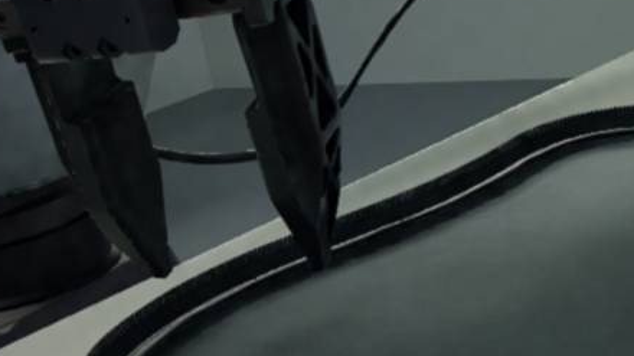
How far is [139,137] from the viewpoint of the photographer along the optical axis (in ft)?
1.18

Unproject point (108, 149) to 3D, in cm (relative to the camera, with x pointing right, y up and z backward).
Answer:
(-5.4, 0.7, -34.6)

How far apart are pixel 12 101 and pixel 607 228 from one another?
28.3 centimetres

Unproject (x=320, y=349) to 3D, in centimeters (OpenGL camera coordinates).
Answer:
(0.1, -4.7, -36.5)

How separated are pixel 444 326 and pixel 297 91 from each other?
3.38 inches

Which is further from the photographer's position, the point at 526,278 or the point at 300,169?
the point at 526,278

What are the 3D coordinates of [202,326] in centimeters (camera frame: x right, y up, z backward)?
(-3.4, -4.5, -40.0)

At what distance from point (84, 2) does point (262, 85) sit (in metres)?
0.04

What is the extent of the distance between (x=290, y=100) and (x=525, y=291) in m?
0.10

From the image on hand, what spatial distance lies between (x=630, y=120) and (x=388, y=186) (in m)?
0.10

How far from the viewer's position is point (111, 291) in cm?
64.8

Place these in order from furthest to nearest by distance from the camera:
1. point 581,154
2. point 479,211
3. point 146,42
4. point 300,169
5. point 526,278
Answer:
point 581,154
point 479,211
point 526,278
point 300,169
point 146,42

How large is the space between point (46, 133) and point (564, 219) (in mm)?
265

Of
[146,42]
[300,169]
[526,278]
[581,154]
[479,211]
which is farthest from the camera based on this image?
[581,154]

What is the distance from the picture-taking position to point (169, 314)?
0.40m

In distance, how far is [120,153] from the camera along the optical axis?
35.1 cm

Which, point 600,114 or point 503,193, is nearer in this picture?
point 503,193

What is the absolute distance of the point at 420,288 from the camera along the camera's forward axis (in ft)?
1.30

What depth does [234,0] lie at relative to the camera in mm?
296

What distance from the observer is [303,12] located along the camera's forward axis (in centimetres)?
31.9

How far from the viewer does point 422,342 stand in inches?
13.95

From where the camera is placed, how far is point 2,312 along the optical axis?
2.067ft

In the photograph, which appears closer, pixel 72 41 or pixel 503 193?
pixel 72 41
